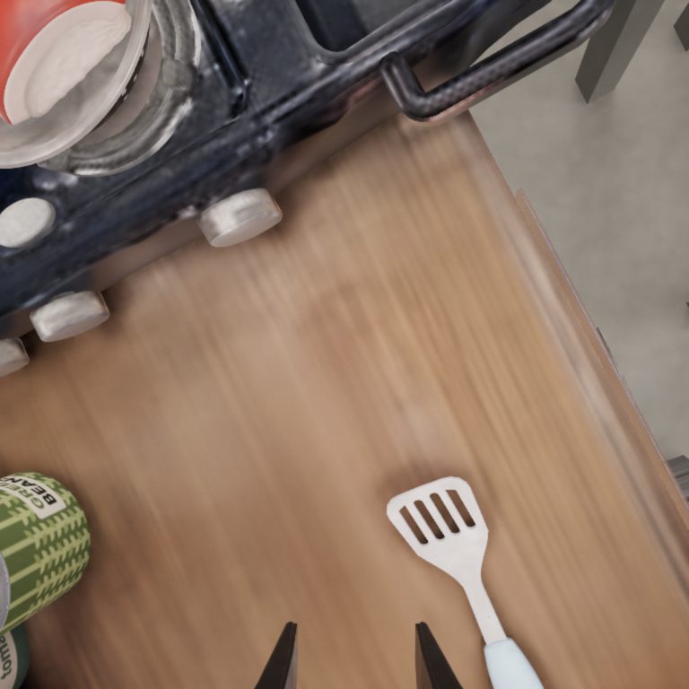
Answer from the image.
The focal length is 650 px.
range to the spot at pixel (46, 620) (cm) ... 31
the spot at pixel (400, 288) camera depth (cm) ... 27
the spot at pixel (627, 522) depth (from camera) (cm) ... 25
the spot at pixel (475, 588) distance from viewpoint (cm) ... 26
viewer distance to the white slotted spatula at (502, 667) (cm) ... 26
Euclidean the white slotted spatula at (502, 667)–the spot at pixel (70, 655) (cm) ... 21
